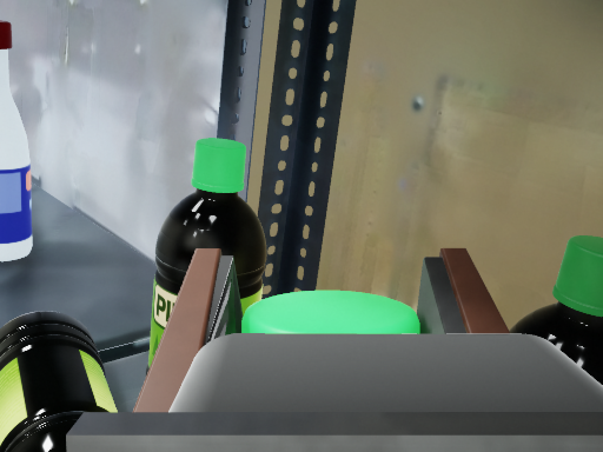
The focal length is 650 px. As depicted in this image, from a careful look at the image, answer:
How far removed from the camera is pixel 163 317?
1.234 ft

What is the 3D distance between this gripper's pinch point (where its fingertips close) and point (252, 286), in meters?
0.27

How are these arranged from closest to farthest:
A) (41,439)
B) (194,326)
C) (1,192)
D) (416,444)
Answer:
(416,444) < (194,326) < (41,439) < (1,192)

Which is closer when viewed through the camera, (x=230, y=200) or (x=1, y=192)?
(x=230, y=200)

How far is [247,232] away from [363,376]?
1.102 feet

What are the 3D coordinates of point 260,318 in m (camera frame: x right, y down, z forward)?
(-0.006, 0.014, 0.100)

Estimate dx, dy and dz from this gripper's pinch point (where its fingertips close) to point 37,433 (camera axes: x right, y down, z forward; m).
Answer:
(-0.130, 0.083, 0.195)

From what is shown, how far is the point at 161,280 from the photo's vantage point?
14.76 inches

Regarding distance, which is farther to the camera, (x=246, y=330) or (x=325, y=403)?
(x=246, y=330)

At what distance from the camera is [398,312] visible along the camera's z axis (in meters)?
0.10

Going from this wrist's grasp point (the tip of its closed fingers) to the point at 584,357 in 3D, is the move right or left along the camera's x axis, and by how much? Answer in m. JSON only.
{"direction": "right", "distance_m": 0.106}

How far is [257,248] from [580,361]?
0.598ft

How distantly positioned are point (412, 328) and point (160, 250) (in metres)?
0.29

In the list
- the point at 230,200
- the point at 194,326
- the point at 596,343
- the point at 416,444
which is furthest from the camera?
the point at 230,200

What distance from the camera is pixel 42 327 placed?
39.4 cm

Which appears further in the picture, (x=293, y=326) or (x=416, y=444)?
(x=293, y=326)

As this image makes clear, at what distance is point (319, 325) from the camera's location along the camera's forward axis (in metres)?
0.10

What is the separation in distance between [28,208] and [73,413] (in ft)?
1.28

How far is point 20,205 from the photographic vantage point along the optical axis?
0.65m

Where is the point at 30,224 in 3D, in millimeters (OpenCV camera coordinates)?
(-277, -2, 668)

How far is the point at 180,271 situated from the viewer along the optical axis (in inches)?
14.25

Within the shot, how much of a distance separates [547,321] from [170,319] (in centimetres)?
21.7

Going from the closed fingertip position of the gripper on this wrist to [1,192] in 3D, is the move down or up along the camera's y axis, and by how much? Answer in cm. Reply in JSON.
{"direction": "up", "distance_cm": 4.8}

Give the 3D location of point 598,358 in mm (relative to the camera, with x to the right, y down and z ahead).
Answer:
(117, 52, 256)

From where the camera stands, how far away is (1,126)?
2.010ft

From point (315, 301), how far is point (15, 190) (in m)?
0.60

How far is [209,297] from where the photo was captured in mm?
98
